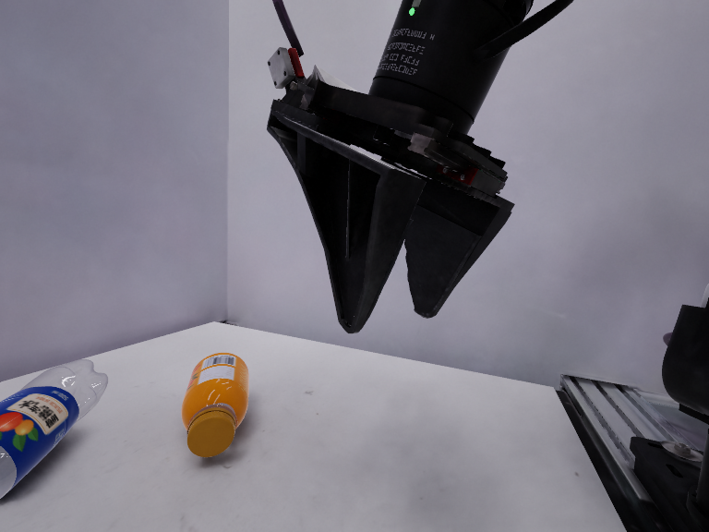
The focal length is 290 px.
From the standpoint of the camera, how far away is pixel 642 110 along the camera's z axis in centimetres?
44.0

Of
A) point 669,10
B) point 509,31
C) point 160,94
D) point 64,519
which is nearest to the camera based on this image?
point 509,31

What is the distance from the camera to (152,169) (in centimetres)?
58.1

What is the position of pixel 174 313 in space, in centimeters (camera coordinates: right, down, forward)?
(-39.4, 10.4, 64.2)

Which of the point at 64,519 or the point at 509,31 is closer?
the point at 509,31

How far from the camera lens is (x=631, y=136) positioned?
1.462 ft

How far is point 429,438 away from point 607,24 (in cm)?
64.5

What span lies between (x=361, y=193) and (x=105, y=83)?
634 millimetres

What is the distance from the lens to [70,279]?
476 millimetres

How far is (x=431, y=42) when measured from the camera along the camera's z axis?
12.4 centimetres

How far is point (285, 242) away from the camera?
69.7 cm

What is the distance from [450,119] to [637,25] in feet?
1.836

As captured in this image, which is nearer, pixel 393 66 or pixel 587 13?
pixel 393 66

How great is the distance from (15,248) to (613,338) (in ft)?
2.973

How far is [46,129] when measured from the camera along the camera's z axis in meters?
0.439

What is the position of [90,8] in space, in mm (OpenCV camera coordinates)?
(-427, -415, 475)

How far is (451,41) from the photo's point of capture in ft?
0.402
